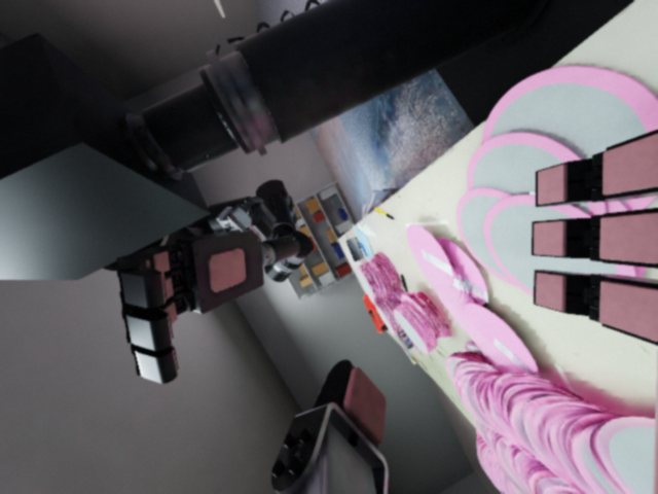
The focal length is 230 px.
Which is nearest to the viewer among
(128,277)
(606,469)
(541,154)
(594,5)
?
(128,277)

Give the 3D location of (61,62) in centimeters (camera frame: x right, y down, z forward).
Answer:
(-35.7, -24.6, 31.2)

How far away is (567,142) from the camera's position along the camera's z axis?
221 millimetres

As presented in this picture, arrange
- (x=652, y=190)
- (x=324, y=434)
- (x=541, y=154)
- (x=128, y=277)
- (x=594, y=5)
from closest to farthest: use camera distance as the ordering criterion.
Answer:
(x=324, y=434) < (x=652, y=190) < (x=128, y=277) < (x=541, y=154) < (x=594, y=5)

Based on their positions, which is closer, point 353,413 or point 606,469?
point 353,413

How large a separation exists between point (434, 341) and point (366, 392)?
27.57 inches

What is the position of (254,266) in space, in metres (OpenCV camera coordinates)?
(-0.133, 0.034, 0.419)

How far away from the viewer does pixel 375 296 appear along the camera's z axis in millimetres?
984

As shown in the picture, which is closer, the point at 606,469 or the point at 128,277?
the point at 128,277

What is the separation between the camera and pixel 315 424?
81 millimetres

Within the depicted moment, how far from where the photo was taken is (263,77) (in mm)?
364

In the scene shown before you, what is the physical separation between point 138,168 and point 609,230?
0.518 meters

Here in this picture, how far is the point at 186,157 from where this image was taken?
412 millimetres

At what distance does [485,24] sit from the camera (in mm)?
434

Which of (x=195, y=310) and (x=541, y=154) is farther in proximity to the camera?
(x=195, y=310)

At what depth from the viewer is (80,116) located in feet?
0.969

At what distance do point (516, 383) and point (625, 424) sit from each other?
0.462 feet

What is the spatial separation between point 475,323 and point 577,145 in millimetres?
398

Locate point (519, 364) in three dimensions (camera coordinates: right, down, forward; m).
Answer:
(0.345, 0.213, 0.423)

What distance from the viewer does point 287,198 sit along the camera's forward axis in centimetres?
78.9

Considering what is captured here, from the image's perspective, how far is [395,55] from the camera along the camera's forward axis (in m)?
0.405

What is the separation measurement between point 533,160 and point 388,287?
30.42 inches

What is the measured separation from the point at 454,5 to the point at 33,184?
0.674 m
